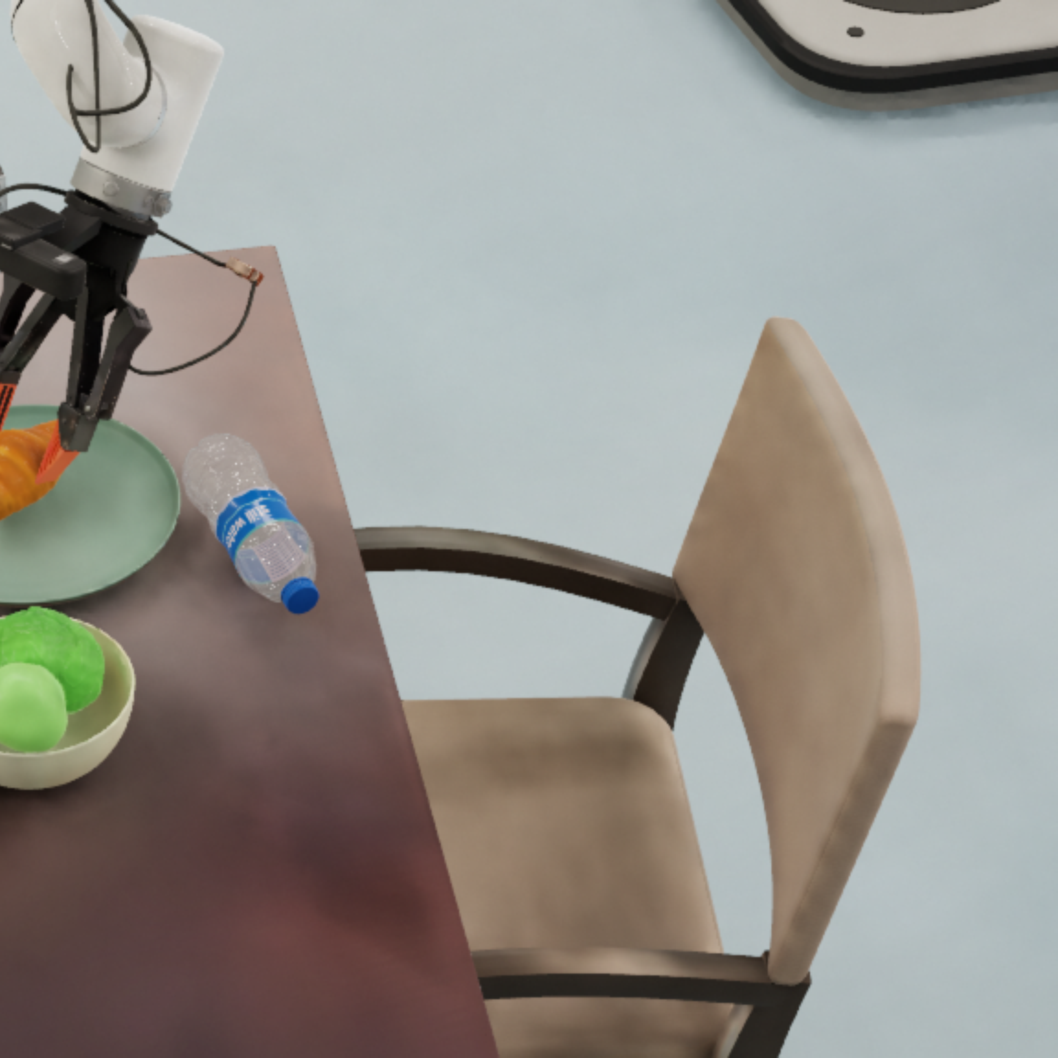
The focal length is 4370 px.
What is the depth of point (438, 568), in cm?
394.1
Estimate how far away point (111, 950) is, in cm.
339.4
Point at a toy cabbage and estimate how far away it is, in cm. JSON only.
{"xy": [39, 647], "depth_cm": 350.5}
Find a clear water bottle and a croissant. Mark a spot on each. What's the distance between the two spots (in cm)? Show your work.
Clear water bottle: pixel (269, 544), depth ≈ 365.6 cm
Croissant: pixel (2, 493), depth ≈ 371.9 cm
Difference across the image ≈ 22.9 cm
Depth difference = 371.9 − 365.6 = 6.3 cm
Total distance = √(difference across the image² + depth difference²) = √(22.9² + 6.3²) = 23.8 cm
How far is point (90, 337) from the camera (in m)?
3.717
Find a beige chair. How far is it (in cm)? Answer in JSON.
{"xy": [562, 840], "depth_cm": 384.7}
